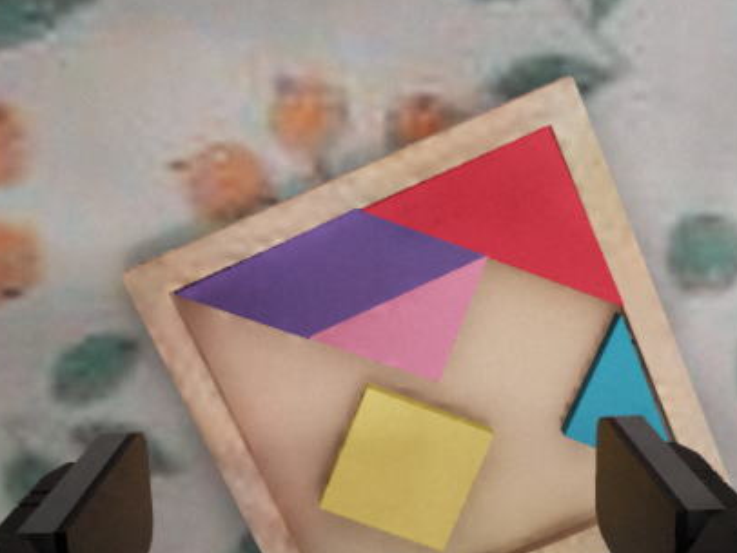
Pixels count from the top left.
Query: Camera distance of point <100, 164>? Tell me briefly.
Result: Roughly 20.4 cm.
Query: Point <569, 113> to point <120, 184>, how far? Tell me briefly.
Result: Estimated: 11.2 cm.
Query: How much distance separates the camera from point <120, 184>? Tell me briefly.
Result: Approximately 20.5 cm.
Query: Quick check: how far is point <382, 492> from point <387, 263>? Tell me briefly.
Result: Best guess: 6.0 cm.
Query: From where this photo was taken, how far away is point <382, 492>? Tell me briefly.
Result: Around 21.4 cm.
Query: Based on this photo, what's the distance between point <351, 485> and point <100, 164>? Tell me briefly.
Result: About 10.3 cm.
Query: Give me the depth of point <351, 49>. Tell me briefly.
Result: Around 19.9 cm.
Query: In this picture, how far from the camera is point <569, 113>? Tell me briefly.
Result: Maybe 19.5 cm.
